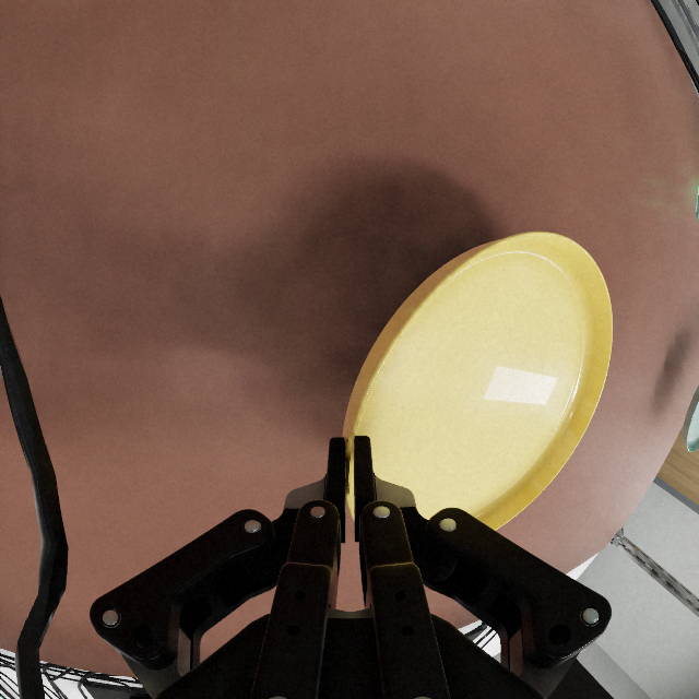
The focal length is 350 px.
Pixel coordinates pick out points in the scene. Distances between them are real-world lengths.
straight-line distance point 612,99 to point 57,197	462 millimetres
estimated depth of point 612,99	221 millimetres
point 324,79 z-depth	146 millimetres
